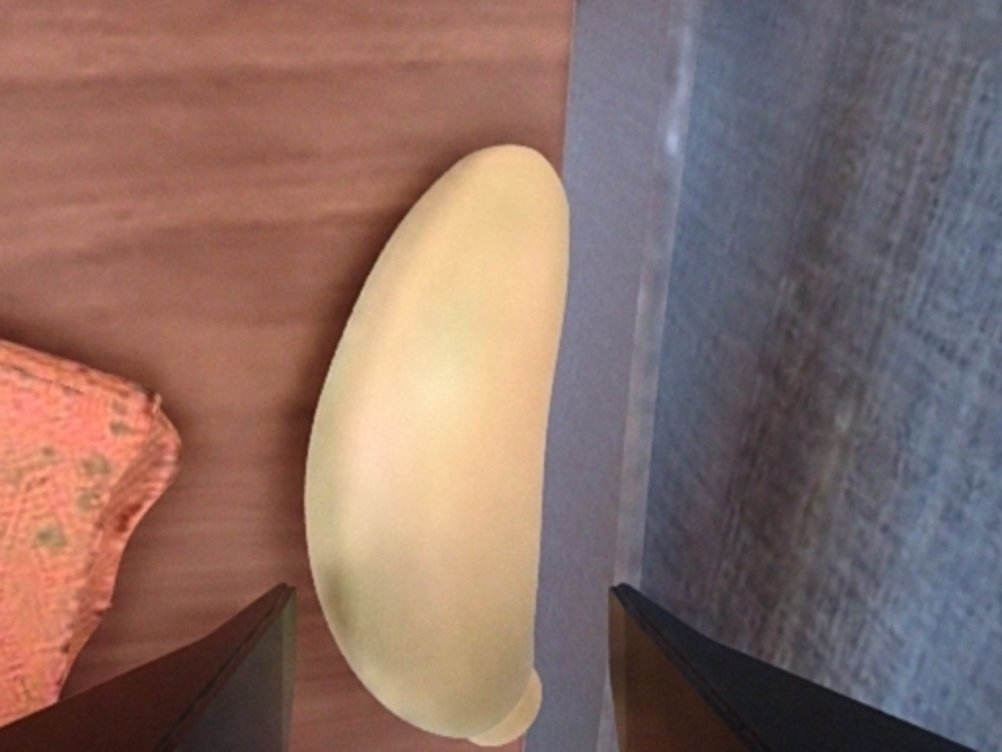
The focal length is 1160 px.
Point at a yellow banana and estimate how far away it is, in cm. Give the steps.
Pixel: (433, 560)
Endpoints: (414, 724), (449, 169)
Apparent size = √((449 − 414)² + (724 − 169)²) = 556 px
Physical size ≈ 7.5 cm
Distance from the camera = focal length × physical size ÷ apparent size = 1160 × 7.5 ÷ 556 = 15.6 cm
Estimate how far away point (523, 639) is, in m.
0.162
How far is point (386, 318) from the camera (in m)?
0.148
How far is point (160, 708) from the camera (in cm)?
10.4
